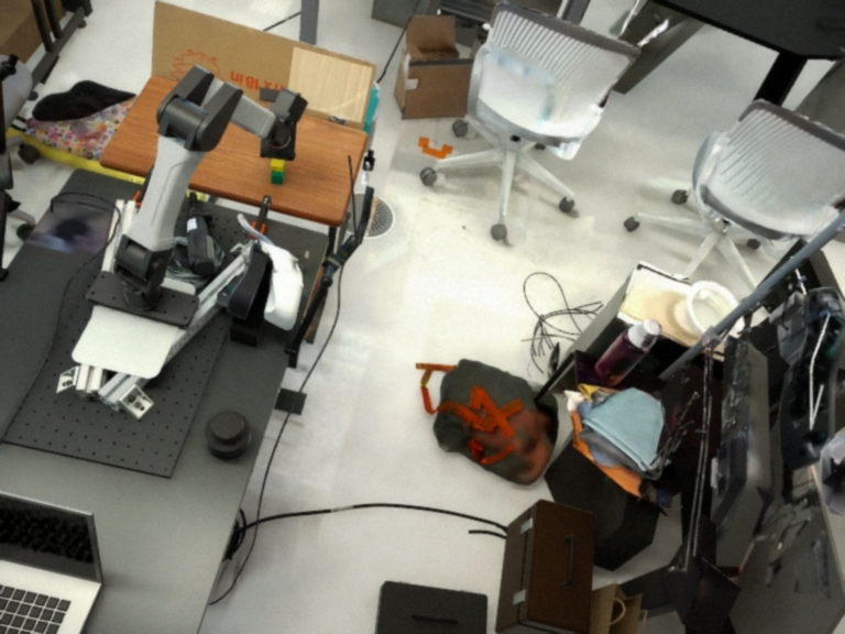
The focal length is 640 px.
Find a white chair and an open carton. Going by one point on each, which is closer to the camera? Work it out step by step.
White chair: at (789, 178), depth ≈ 223.8 cm
Open carton: at (434, 66), depth ≈ 275.1 cm
Compare the depths: 223.8 < 275.1
Answer: white chair
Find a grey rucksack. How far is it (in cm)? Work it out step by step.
Pixel: (517, 435)
Edge pixels: (422, 395), (555, 443)
Size in the image = √((555 - 422)² + (443 - 395)²) = 141 px
Real size ≈ 47.1 cm
Depth = focal length × real size / size in the image = 640 × 47.1 / 141 = 213.8 cm
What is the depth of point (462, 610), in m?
1.78
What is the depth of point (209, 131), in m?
1.08
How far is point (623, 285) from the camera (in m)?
2.04
